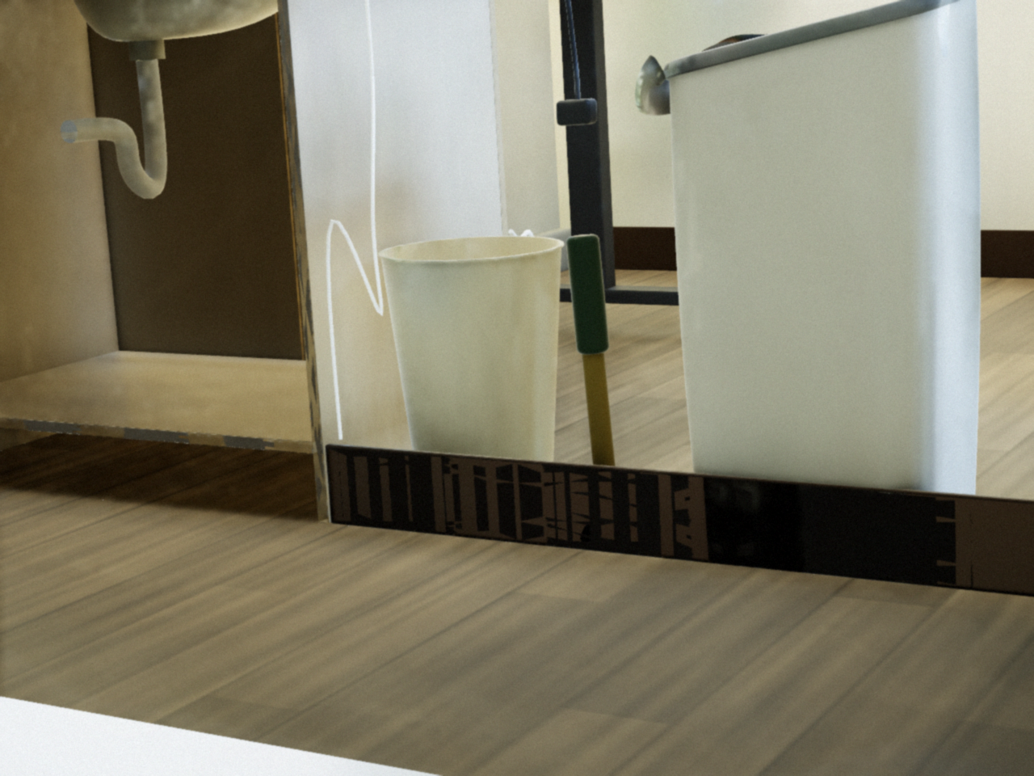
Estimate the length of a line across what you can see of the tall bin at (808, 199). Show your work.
Physical span ≈ 54.8 cm
Opposite edges: (806, 24), (813, 482)
Span in pixels = sqrt((813 - 806)^2 + (482 - 24)^2) = 458 px
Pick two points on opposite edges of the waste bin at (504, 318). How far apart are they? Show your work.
Physical span ≈ 23.0 cm
Opposite edges: (395, 341), (557, 349)
Span in pixels = sqrt((557 - 395)^2 + (349 - 341)^2) = 162 px
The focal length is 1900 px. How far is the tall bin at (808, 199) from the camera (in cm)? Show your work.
Depth = focal length * physical span / span in pixels = 1900 * 54.8 / 458 = 227.3 cm
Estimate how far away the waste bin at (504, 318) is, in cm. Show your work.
Depth = focal length * physical span / span in pixels = 1900 * 23.0 / 162 = 269.8 cm
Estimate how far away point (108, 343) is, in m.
3.518
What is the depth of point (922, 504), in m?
2.246
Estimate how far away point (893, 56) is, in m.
2.177
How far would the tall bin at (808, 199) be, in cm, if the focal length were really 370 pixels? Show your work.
Depth = focal length * physical span / span in pixels = 370 * 54.8 / 458 = 44.3 cm
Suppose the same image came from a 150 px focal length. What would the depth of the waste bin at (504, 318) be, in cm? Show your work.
Depth = focal length * physical span / span in pixels = 150 * 23.0 / 162 = 21.3 cm
